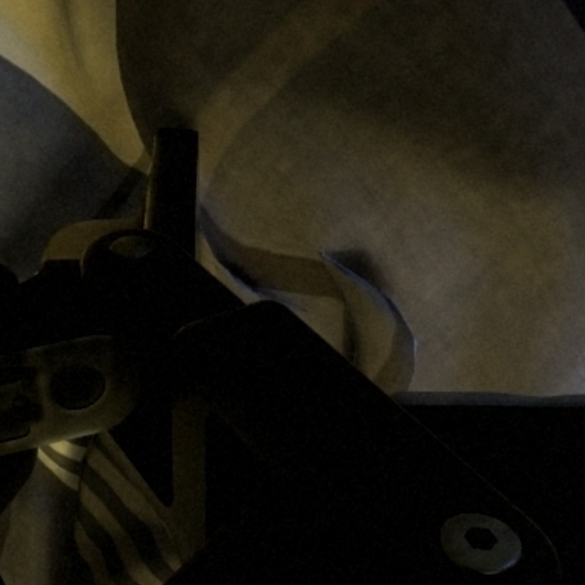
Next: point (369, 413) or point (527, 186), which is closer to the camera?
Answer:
point (369, 413)
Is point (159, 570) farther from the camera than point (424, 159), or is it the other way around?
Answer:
point (159, 570)
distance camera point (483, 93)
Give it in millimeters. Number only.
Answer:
145
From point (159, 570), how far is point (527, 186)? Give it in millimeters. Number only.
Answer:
145
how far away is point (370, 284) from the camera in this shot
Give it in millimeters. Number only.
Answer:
162
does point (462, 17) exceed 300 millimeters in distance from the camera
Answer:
No
